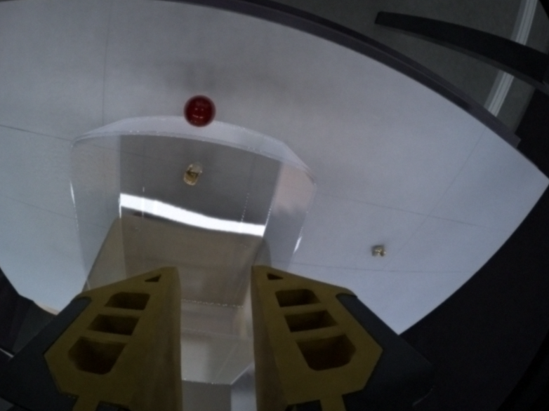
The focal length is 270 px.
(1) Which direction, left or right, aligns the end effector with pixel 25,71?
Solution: My answer: left.
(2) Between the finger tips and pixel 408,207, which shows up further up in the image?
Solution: In the image, pixel 408,207 appears further up.
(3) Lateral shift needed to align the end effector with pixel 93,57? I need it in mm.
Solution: It's 78 millimeters to the left.
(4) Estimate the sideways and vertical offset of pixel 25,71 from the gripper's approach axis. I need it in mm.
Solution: Go 141 millimeters to the left and 79 millimeters up.
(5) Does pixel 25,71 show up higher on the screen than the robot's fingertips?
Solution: Yes.
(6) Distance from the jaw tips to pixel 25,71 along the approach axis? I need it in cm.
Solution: Approx. 10.1 centimeters.
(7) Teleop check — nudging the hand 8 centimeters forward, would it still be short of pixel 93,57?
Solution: Yes.
